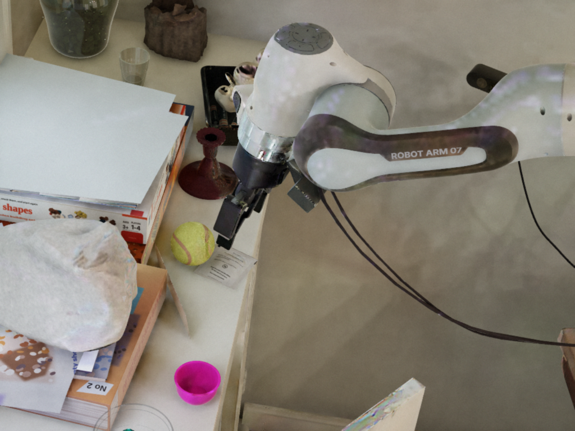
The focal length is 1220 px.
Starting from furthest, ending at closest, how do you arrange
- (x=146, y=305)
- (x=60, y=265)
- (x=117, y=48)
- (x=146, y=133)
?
(x=117, y=48) > (x=146, y=133) > (x=146, y=305) > (x=60, y=265)

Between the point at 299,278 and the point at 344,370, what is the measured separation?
29.2cm

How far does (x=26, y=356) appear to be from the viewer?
152.3 centimetres

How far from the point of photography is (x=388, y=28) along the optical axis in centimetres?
218.2

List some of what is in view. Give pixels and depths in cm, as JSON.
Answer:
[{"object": "crumpled cloth bag", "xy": [80, 267], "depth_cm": 146.3}, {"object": "papers", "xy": [117, 129], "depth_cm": 179.1}, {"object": "brown wood stump", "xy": [178, 36], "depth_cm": 212.4}, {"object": "small glass", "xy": [132, 74], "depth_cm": 203.9}, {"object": "dark candlestick holder", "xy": [209, 180], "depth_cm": 189.0}]

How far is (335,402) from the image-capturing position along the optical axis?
284.4 cm

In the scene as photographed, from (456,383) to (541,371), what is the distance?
19.0 centimetres

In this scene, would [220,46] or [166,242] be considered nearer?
[166,242]

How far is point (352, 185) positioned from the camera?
1452mm

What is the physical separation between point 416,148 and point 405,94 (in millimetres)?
876

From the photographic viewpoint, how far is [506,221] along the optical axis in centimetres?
243.5

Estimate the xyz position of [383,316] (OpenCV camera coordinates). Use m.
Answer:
(0.207, 0.219, 2.647)

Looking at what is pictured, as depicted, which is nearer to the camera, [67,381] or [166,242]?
[67,381]

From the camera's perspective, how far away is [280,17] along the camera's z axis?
2194 mm

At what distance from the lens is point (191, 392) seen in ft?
5.196

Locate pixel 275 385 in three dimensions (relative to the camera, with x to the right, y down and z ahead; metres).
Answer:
(-0.028, 0.393, 2.830)

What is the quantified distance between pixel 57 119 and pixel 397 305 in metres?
1.059

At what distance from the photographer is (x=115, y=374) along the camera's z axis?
1.527 meters
